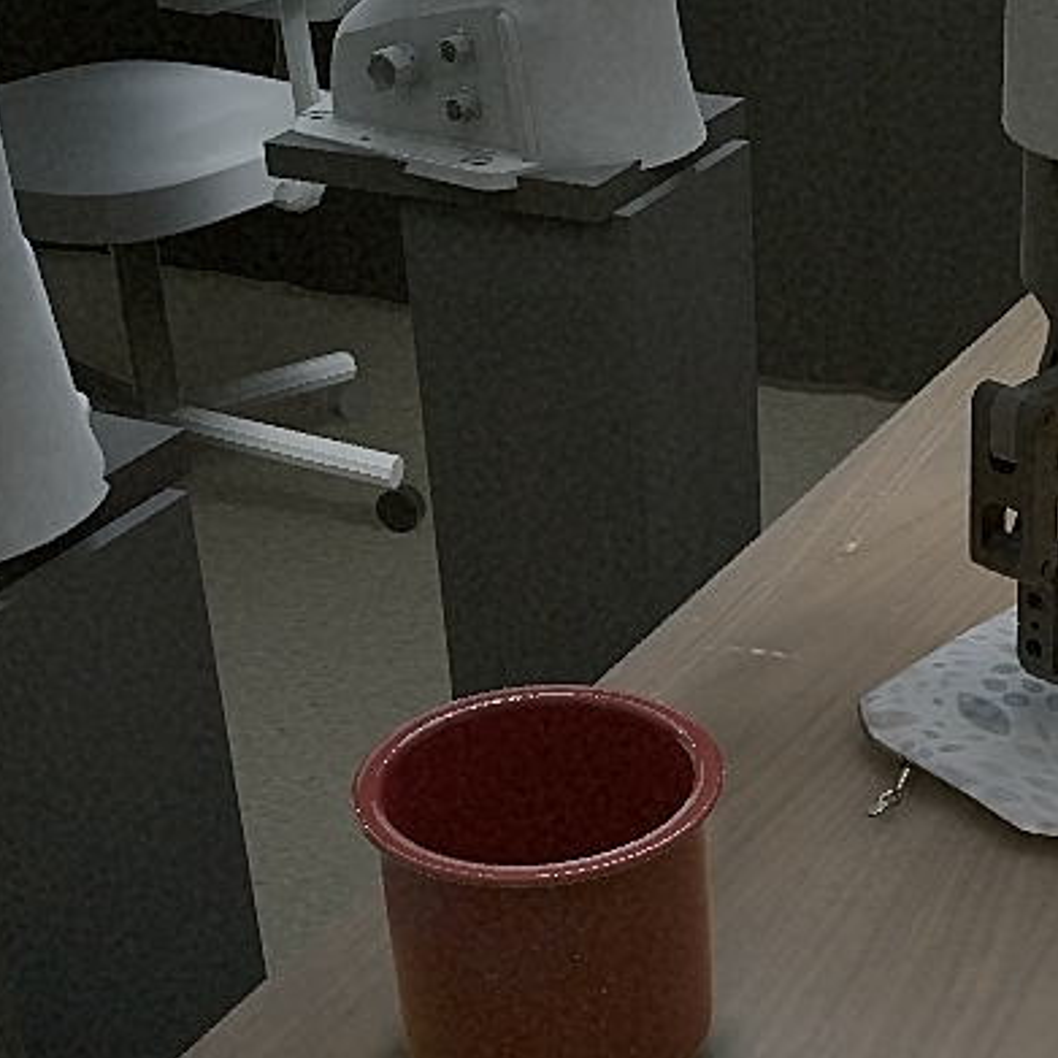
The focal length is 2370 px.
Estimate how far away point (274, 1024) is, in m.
0.63
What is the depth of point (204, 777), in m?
0.97
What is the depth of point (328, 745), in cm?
244.1
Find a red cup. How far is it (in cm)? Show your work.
Position in the image: (583, 991)
Opposite edges: (384, 902), (708, 902)
Size in the image = 708 - 384 = 324 px
Real size ~ 7.9 cm
Depth = focal length * real size / size in the image = 2370 * 7.9 / 324 = 57.8 cm
